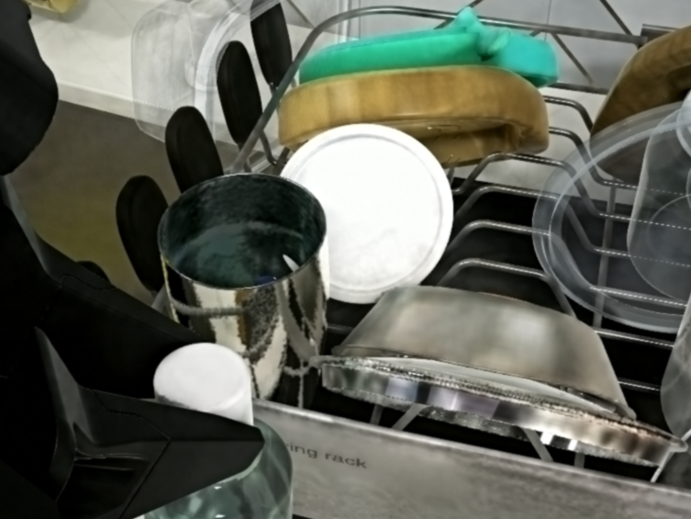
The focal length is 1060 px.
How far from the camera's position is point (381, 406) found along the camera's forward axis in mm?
493

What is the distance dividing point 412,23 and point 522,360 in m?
0.479

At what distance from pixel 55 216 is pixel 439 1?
14.82 inches

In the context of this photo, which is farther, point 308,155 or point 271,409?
point 308,155

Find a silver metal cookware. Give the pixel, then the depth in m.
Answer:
(451,313), 0.411 m

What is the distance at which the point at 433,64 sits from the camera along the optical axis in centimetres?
50.3

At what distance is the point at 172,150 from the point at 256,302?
14.2cm

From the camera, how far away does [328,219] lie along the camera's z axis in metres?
0.473

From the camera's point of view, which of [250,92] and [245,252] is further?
[250,92]

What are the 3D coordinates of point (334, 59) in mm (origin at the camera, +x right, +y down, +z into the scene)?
(-5, -100, 526)

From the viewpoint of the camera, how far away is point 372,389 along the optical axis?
383 millimetres

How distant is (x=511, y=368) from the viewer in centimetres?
39.2

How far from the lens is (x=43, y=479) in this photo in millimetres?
176

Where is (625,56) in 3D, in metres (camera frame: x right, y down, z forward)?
(0.202, -0.147, 0.768)

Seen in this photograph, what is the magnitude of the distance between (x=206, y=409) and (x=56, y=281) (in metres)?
0.044

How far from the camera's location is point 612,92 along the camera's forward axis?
535 millimetres

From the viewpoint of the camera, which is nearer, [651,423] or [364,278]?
[364,278]

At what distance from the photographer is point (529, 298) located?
62.1cm
